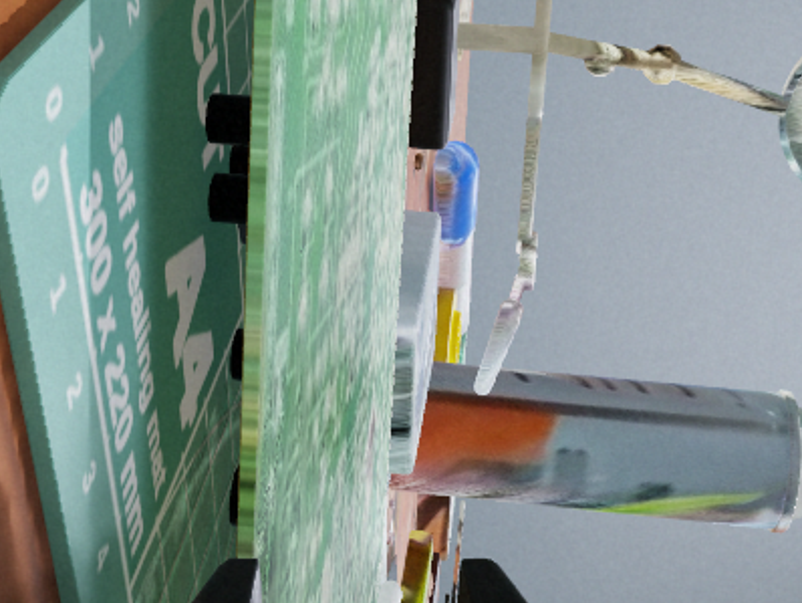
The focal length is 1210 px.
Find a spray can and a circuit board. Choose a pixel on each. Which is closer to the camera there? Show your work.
Spray can: pixel (672, 428), depth ≈ 39.6 cm
Circuit board: pixel (359, 67), depth ≈ 16.0 cm
Depths: 16.0 < 39.6
Closer: circuit board
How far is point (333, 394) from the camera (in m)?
0.161
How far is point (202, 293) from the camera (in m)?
0.141
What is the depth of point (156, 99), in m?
0.117
